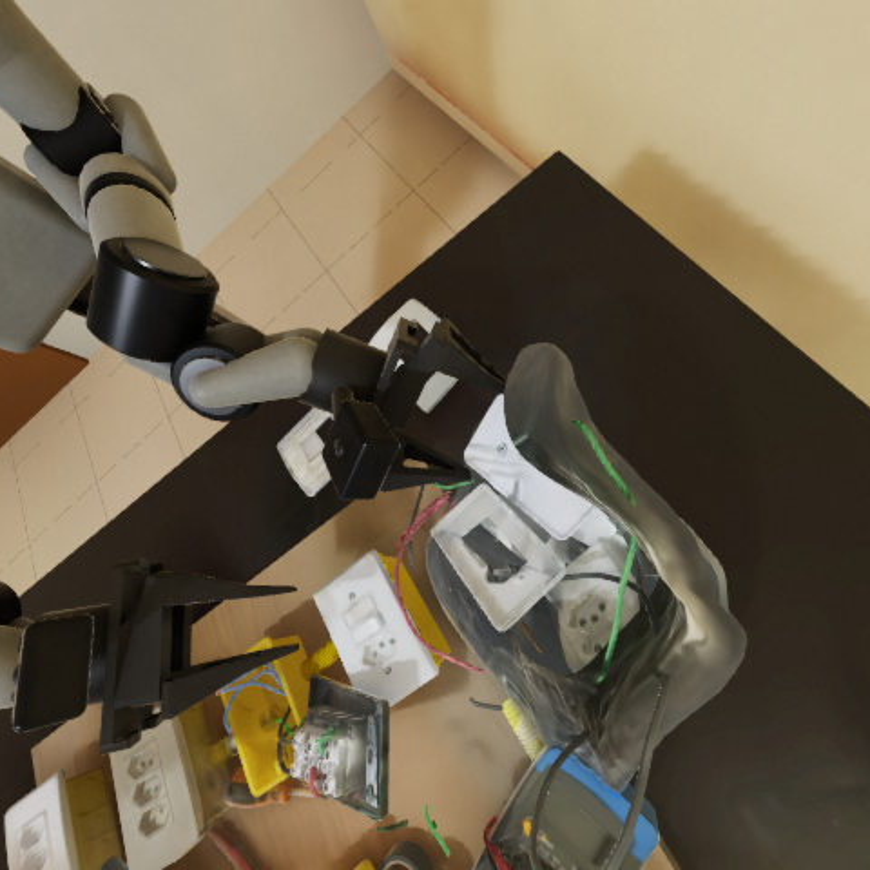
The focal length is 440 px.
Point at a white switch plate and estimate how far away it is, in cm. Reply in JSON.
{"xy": [377, 669], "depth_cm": 34.6}
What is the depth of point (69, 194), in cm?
38.9
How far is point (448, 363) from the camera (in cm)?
28.1
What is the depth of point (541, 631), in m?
0.361
